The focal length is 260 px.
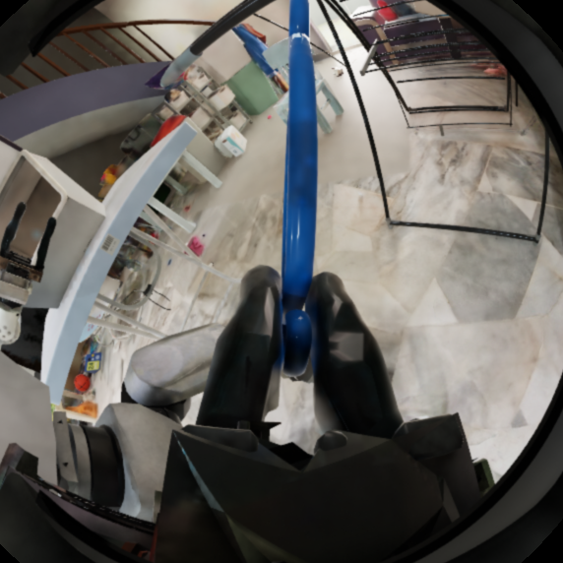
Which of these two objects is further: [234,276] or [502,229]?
[234,276]

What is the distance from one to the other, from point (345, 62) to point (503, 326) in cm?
91.3

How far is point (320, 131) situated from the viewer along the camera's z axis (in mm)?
1524

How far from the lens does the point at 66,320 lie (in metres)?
0.40

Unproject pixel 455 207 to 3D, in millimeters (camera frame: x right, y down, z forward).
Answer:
(664, -284, 803)

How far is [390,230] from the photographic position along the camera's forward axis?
93.1 cm

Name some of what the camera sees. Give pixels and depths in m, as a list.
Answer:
- black drying rack (535, 237): 0.537 m
- light blue chair (327, 93): 1.367 m
- blue hanger (299, 8): 0.058 m

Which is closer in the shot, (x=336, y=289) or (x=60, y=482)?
(x=336, y=289)

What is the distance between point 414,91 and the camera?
1.20m

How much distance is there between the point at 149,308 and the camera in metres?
1.75

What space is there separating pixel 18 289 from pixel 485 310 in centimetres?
102.8

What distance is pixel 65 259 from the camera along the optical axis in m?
0.51

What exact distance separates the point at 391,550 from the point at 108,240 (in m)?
0.60

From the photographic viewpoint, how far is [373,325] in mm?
816

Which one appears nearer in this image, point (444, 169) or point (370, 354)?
point (370, 354)

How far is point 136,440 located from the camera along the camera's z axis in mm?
181

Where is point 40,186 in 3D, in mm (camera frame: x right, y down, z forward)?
(-838, -341, 577)

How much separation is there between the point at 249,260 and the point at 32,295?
1.00 meters
